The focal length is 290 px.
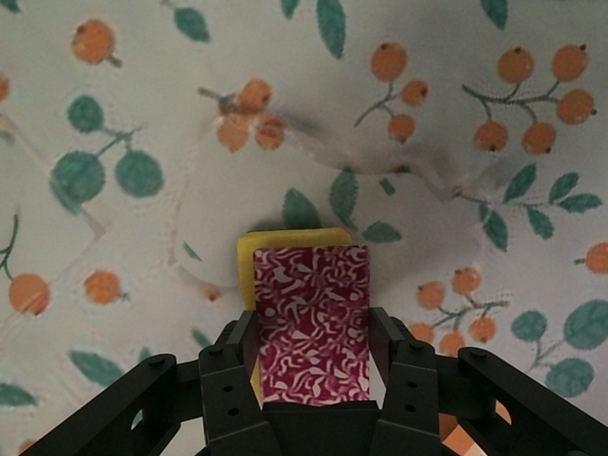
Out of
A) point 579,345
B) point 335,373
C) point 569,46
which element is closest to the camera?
point 335,373

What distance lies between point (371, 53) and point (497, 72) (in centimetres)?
7.7

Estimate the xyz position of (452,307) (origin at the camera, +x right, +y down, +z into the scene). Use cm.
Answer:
(9.8, 5.3, 19.3)

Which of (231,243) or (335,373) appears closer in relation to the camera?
(335,373)

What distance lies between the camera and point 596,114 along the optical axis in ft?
0.59

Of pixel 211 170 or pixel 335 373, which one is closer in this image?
pixel 335 373

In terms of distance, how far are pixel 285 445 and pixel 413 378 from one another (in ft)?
0.12

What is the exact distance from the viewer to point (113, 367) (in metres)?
0.20

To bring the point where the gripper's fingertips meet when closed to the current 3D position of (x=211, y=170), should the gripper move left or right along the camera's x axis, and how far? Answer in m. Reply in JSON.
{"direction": "left", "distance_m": 0.063}

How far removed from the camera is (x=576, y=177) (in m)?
0.18

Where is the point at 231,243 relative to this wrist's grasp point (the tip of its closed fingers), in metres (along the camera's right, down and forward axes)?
(-0.052, -0.041, 0.044)

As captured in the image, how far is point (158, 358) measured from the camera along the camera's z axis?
0.10m

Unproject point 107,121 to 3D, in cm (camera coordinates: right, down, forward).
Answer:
(-12.2, -6.6, 18.1)

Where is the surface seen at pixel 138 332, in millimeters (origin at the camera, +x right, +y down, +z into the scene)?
(-112, 71, 196)

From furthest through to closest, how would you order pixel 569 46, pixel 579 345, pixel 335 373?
pixel 579 345, pixel 569 46, pixel 335 373

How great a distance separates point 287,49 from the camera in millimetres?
176

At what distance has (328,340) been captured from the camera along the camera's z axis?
14.9 cm

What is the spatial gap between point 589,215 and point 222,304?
244 millimetres

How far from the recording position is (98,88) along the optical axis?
7.06 inches

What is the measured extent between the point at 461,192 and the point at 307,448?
0.563 ft

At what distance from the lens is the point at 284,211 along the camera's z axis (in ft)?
0.61

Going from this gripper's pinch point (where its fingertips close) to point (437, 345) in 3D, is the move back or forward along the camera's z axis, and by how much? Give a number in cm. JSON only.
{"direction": "forward", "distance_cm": 5.0}

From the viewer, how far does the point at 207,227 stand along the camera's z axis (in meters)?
0.19

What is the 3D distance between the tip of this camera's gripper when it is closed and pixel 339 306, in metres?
0.02

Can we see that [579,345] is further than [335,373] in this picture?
Yes

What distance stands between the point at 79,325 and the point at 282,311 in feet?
0.49

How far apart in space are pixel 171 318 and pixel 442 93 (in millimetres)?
225
